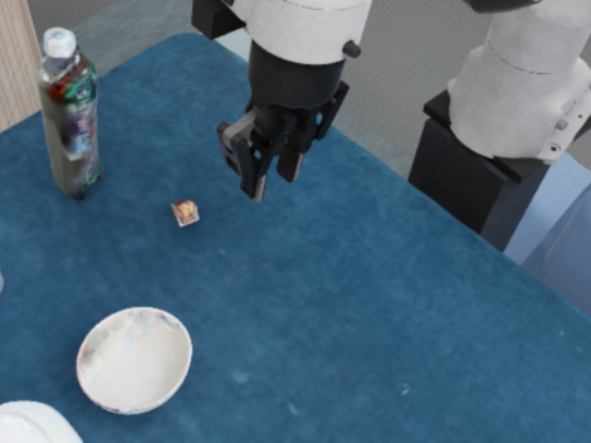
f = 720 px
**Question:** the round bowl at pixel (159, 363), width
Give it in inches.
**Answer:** 4.6 inches.

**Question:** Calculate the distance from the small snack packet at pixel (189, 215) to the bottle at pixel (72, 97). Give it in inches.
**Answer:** 7.9 inches.

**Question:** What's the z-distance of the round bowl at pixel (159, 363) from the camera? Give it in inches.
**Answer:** 30.3 inches.

